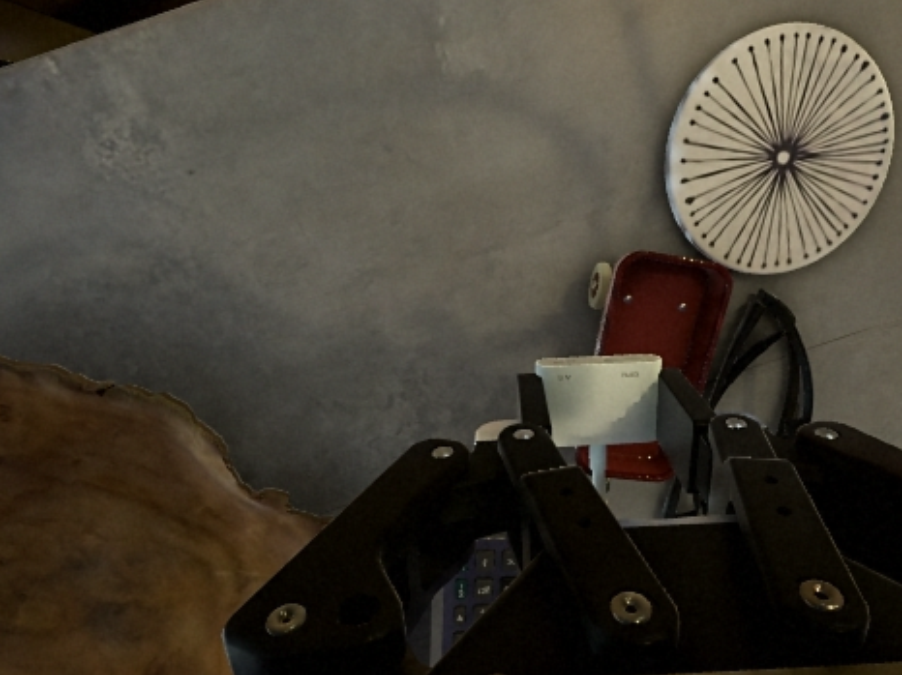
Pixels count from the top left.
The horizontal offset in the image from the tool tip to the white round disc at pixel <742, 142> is 3.0 inches to the right.
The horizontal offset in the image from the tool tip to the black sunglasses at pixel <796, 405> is 4.8 inches to the right.
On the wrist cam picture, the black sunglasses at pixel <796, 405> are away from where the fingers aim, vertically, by 1.9 inches down.
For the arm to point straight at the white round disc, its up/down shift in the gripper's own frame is 3.0 inches up.
